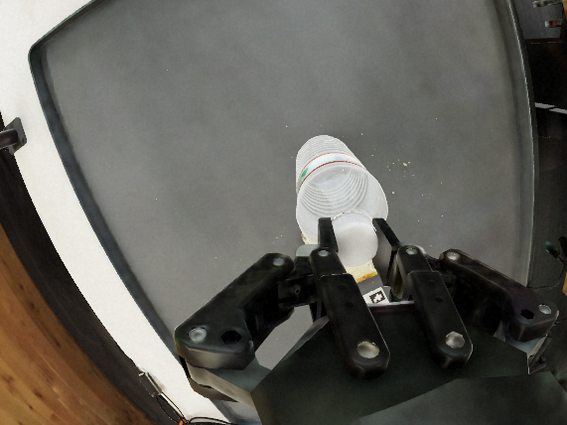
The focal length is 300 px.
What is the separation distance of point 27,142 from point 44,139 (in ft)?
0.14

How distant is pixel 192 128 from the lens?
0.34 meters

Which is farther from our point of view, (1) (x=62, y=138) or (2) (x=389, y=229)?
(1) (x=62, y=138)

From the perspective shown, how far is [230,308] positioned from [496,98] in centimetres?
39.8

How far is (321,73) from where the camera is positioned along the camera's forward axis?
12.19 inches

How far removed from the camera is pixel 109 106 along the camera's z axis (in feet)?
1.08

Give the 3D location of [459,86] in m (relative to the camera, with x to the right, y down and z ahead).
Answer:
(0.211, -0.151, 0.303)

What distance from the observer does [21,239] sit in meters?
1.31

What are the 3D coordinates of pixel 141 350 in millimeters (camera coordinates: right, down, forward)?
(-272, 263, 499)

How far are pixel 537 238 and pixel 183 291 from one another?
1.65 metres

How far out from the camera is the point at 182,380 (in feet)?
1.74

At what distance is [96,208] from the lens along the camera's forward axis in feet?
1.25

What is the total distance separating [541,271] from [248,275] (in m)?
1.90

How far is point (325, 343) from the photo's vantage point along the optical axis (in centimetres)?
8.2

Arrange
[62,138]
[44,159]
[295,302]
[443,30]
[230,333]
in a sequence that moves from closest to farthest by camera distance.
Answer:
[230,333]
[295,302]
[443,30]
[62,138]
[44,159]

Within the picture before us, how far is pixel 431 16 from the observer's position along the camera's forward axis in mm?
273

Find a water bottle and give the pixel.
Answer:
(346,178)

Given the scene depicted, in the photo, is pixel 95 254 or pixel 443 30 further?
pixel 95 254
